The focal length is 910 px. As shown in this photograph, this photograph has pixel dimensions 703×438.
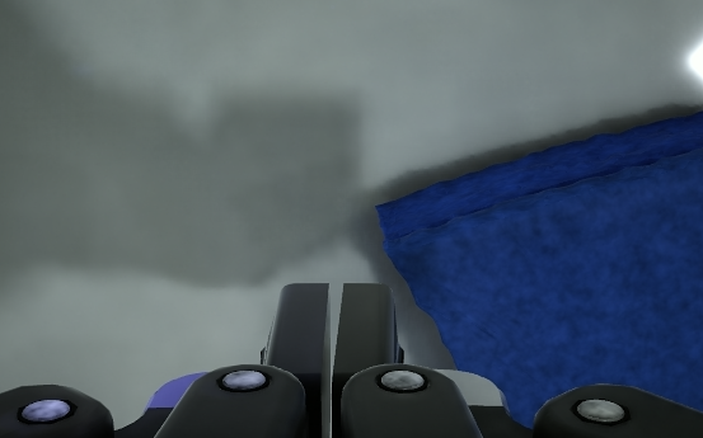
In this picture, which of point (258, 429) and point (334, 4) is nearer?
point (258, 429)

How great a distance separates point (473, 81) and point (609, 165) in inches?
1.19

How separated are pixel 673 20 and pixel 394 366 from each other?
4.14 inches

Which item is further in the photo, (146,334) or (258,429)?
(146,334)

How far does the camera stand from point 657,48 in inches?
6.60

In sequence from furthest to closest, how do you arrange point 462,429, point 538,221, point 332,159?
point 332,159
point 538,221
point 462,429

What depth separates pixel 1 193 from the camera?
0.18 meters

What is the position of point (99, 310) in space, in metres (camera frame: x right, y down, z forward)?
(-0.050, 0.018, 0.182)

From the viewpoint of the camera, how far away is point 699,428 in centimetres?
7.9

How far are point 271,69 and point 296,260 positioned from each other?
0.124ft

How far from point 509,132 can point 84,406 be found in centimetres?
10.8

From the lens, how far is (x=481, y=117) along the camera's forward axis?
0.17 metres

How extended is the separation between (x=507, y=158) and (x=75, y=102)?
82 mm

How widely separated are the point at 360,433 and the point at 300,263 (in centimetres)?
10.2

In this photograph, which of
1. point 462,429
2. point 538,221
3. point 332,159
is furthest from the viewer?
point 332,159

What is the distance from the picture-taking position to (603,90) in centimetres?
17.0

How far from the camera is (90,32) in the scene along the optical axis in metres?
0.17

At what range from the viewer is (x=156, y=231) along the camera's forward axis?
17.8 centimetres

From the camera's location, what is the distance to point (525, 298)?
0.505 feet

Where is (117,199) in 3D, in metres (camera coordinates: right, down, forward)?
(-0.045, -0.004, 0.176)

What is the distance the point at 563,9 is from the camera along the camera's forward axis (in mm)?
166

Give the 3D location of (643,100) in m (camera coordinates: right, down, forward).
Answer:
(0.055, -0.022, 0.170)
